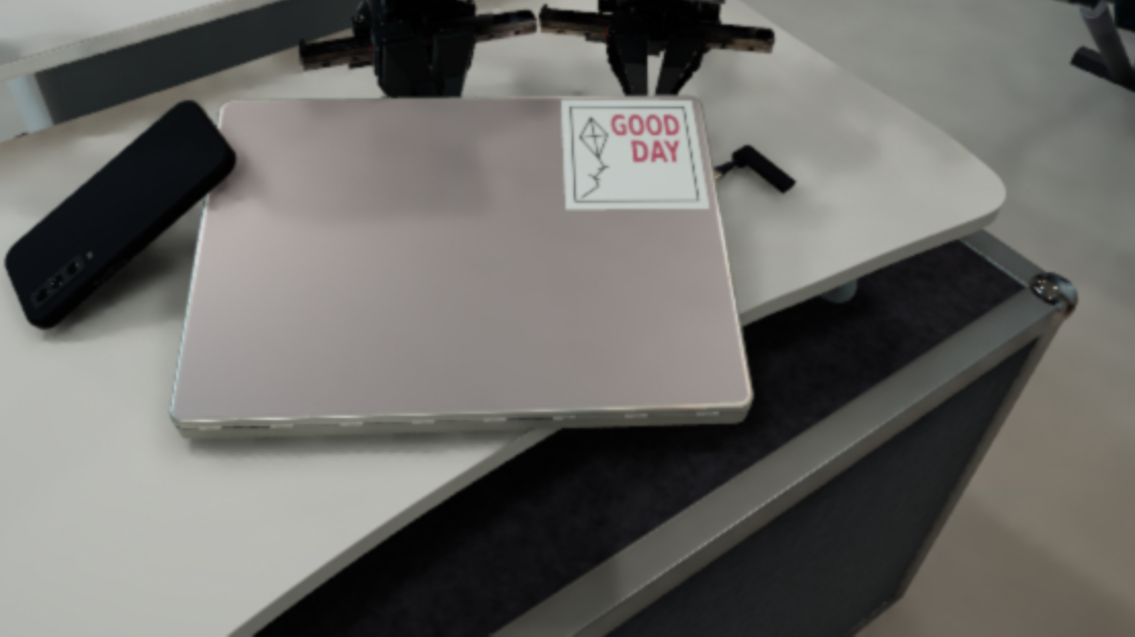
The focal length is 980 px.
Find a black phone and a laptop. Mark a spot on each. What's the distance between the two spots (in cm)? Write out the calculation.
Black phone: pixel (105, 224), depth ≈ 61.5 cm
Laptop: pixel (347, 232), depth ≈ 60.2 cm
Offset across the image ≈ 15.4 cm
Depth offset = 61.5 - 60.2 = 1.3 cm
Total distance = sqrt(offset across the image^2 + depth offset^2) = sqrt(15.4^2 + 1.3^2) = 15.5 cm
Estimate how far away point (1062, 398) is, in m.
1.453
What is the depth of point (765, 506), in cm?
68.6
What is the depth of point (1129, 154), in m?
1.891
